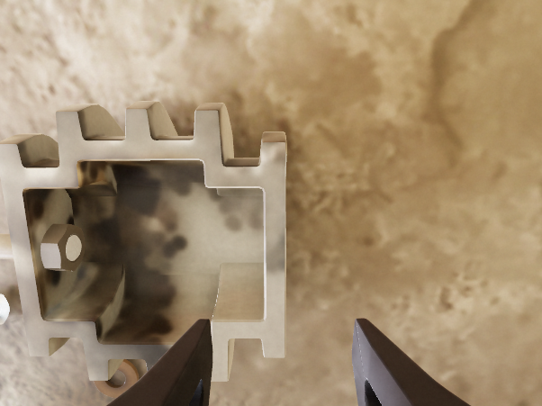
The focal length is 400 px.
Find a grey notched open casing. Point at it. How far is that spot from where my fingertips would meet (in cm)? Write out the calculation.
Where the fingertips would meet: at (281, 336), depth ≈ 10.7 cm
Grey notched open casing: at (186, 222), depth ≈ 17.1 cm
Forward = object depth - fingertip depth = 17.1 - 10.7 = 6.4 cm
Right of the fingertips ≈ -3.8 cm
Down from the fingertips ≈ -2.6 cm
Straight-line distance = √(forward² + right² + down²) = √(6.4² + (-3.8)² + (-2.6)²) = 7.9 cm
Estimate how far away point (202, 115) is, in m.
0.130
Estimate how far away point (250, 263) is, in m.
0.174
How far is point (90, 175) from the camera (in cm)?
14.4
